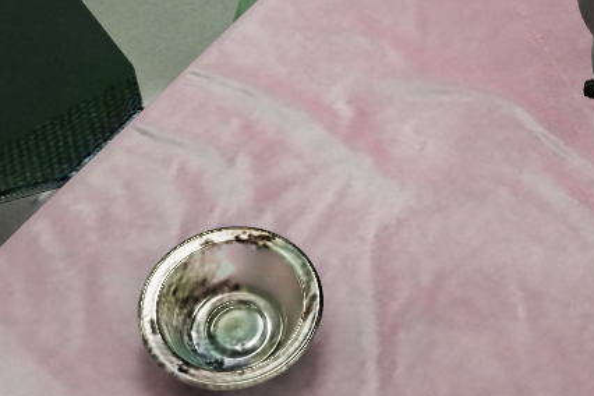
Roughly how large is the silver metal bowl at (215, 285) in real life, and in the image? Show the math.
Real span ≈ 13.1 cm
Opposite edges: (166, 372), (294, 244)
Span in the image = √((294 − 166)² + (372 − 244)²) = 181 px
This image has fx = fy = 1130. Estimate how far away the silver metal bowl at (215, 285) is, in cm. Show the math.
Depth = focal length × real span / span in the image = 1130 × 13.1 / 181 = 81.8 cm
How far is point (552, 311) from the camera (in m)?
0.81
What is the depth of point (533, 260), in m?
0.83
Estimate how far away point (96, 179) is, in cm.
91.3
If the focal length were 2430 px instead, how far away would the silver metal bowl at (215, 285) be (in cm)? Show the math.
Depth = focal length × real span / span in the image = 2430 × 13.1 / 181 = 175.9 cm
